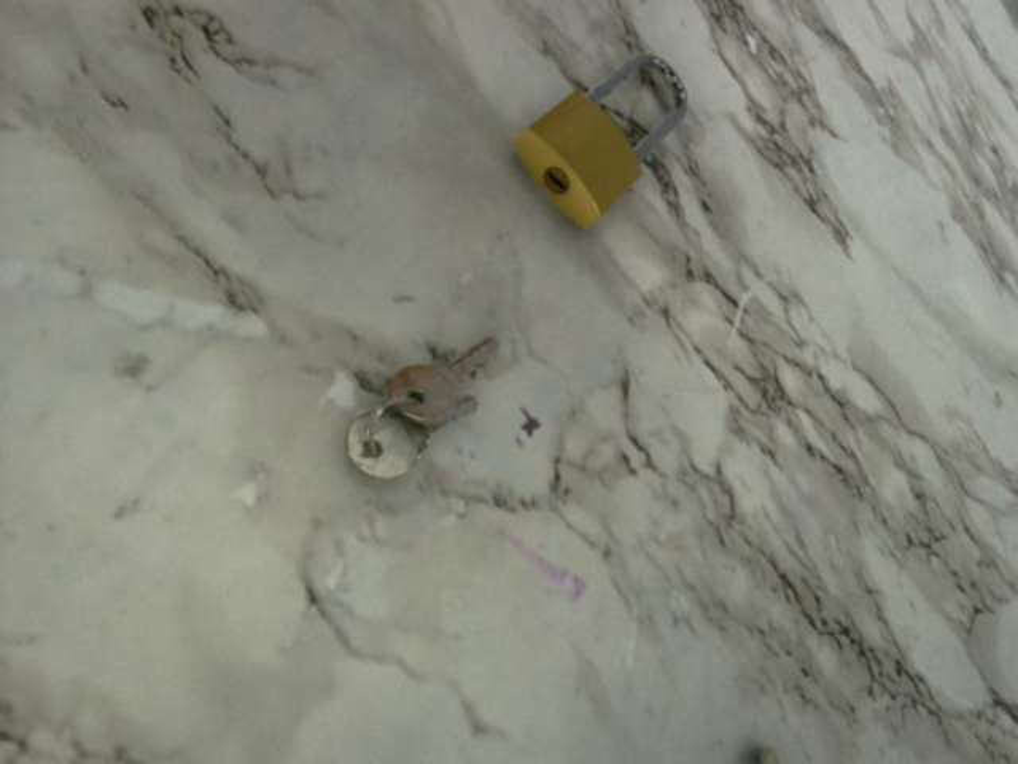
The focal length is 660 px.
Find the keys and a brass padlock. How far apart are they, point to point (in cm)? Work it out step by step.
Keys: at (398, 433), depth ≈ 14.0 cm
Brass padlock: at (606, 163), depth ≈ 18.1 cm
Difference in the image plane ≈ 8.6 cm
Depth difference = 18.1 - 14.0 = 4.1 cm
Straight-line distance = √(difference in the image plane² + depth difference²) = √(8.6² + 4.1²) = 9.5 cm
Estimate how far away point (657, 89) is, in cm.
22.3
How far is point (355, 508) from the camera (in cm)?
13.5
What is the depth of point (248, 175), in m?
0.142
